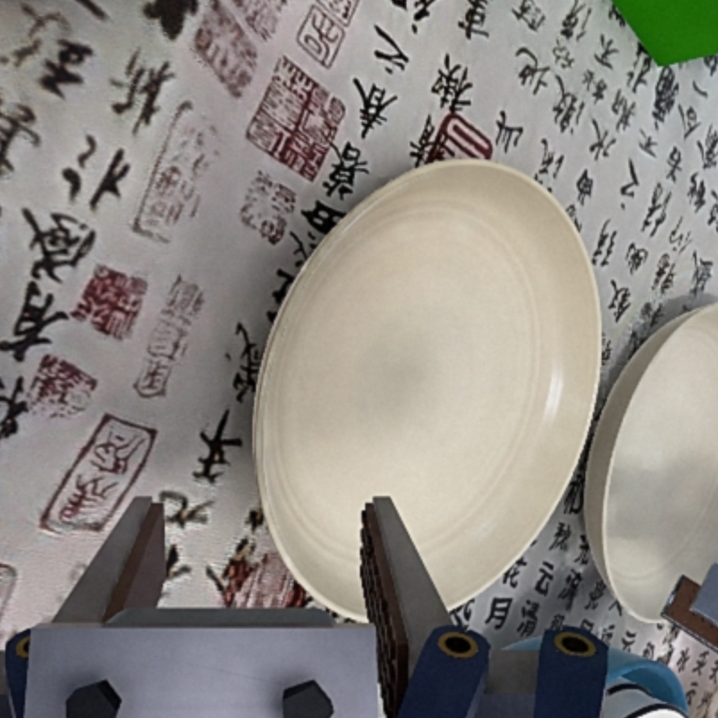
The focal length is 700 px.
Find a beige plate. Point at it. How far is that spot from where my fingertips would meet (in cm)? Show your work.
Where the fingertips would meet: pixel (262, 534), depth: about 17.4 cm
Beige plate: pixel (435, 292), depth: about 30.5 cm
Forward = object depth - fingertip depth = 30.5 - 17.4 = 13.1 cm
Right of the fingertips: about 7.0 cm
Down from the fingertips: about -6.2 cm
Distance = sqrt(forward^2 + right^2 + down^2) = sqrt(13.1^2 + 7.0^2 + (-6.2)^2) = 16.1 cm
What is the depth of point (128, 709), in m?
0.05
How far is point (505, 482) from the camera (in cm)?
34.4
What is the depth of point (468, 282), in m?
0.32
